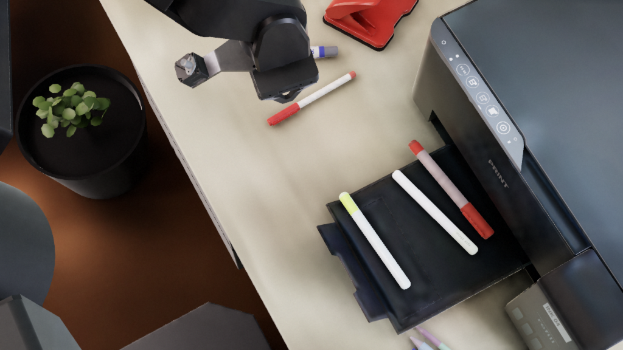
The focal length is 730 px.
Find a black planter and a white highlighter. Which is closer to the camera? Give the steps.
Black planter: at (70, 139), depth ≈ 154.0 cm
White highlighter: at (375, 242), depth ≈ 83.5 cm
Comparison: 83.5 < 154.0
Closer: white highlighter
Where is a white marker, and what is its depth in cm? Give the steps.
Location: (452, 228)
Endpoints: (394, 171), (454, 231)
Apparent size = sqrt((454 - 394)^2 + (231 - 171)^2) = 85 px
True size ≈ 9.9 cm
Depth = focal length * true size / apparent size = 730 * 9.9 / 85 = 85.0 cm
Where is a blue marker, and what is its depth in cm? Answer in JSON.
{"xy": [323, 53], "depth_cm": 95.5}
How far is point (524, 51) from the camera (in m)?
0.776
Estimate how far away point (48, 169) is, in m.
1.514
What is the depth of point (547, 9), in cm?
79.5
